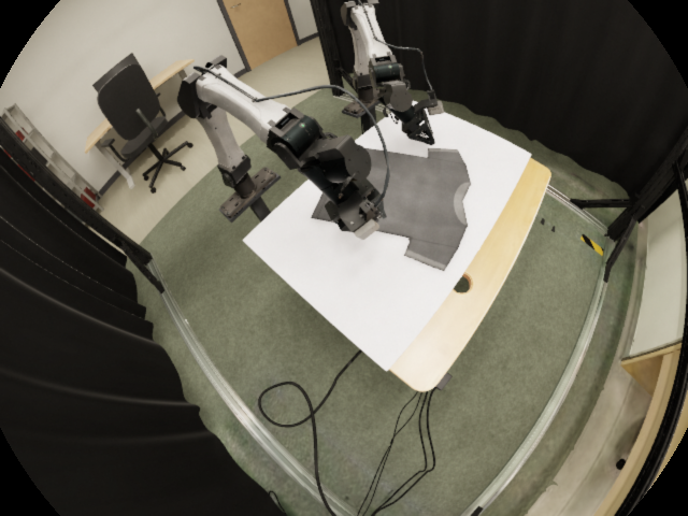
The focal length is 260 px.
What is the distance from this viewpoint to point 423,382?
0.476 meters

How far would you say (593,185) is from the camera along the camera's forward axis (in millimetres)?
1266

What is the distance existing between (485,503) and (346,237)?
1.264 metres

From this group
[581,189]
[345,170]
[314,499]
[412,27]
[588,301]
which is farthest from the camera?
[581,189]

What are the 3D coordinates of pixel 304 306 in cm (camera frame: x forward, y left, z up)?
(125.2, 19.0, -23.6)

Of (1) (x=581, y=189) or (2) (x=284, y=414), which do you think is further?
(1) (x=581, y=189)

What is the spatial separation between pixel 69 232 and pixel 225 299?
0.994 m

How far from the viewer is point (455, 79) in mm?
1325

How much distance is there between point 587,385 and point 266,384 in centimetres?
159.5

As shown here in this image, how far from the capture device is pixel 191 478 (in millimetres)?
539

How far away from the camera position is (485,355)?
1002 millimetres

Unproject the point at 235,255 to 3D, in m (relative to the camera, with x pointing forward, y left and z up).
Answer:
(1.463, 0.634, 0.016)

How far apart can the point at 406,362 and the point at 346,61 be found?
7.369ft

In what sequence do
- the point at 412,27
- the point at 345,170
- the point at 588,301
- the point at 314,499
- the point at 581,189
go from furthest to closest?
1. the point at 581,189
2. the point at 412,27
3. the point at 588,301
4. the point at 314,499
5. the point at 345,170

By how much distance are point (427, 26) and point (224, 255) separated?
6.235 feet

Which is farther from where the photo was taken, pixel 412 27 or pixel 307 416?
pixel 412 27

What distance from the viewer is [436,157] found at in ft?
2.335

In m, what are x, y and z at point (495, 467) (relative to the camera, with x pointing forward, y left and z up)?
(0.756, -0.654, -0.905)

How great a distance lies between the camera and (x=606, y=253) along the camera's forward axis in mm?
1037

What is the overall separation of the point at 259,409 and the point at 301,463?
0.318 meters

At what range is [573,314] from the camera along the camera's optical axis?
0.972 m

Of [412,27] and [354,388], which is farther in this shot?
[412,27]

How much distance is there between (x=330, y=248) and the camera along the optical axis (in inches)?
24.99
